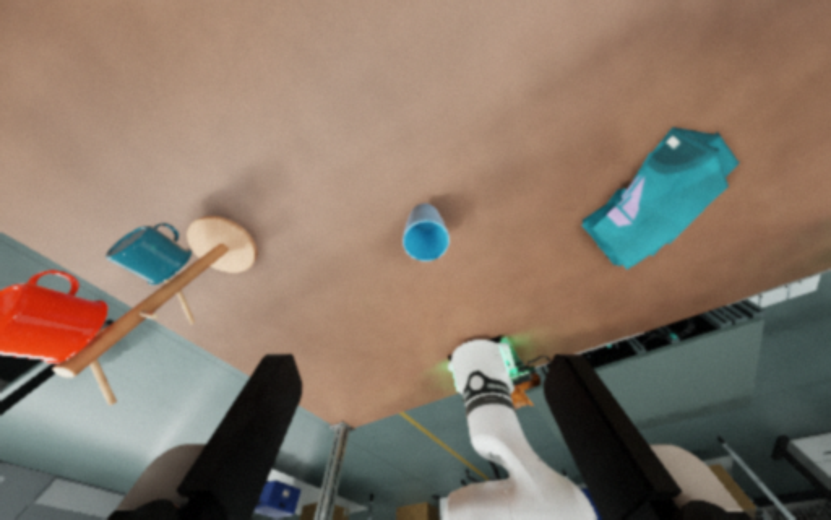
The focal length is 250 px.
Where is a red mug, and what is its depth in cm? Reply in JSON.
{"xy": [44, 325], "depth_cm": 26.7}
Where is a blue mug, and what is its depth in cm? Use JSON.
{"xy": [140, 252], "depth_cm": 37.5}
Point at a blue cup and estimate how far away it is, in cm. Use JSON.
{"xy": [426, 226], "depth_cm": 51.7}
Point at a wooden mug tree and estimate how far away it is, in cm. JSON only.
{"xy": [211, 242], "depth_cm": 52.7}
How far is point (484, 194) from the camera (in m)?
0.486
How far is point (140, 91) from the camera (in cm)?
39.5
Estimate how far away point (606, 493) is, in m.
0.061
